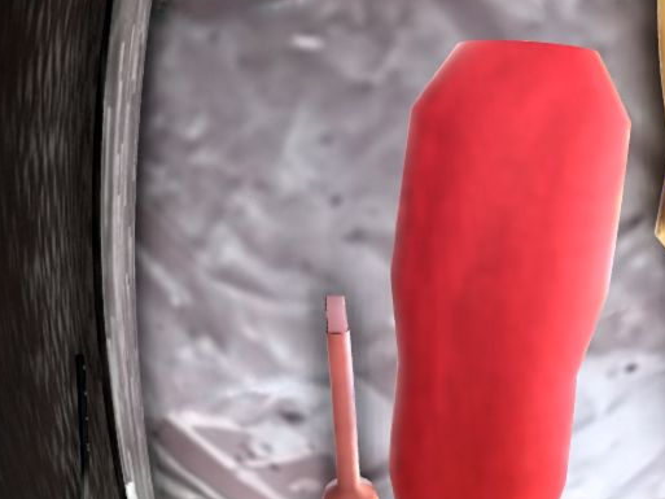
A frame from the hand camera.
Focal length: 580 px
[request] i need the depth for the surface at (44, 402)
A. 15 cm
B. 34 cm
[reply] A
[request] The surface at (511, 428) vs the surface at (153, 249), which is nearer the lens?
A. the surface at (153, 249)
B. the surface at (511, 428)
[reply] B
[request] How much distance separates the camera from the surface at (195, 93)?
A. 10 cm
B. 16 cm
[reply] B
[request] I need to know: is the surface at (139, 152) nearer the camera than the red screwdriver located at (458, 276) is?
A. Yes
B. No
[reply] B
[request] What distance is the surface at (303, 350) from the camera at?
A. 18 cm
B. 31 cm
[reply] A
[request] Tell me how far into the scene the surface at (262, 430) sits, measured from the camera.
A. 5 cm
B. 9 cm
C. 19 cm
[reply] C
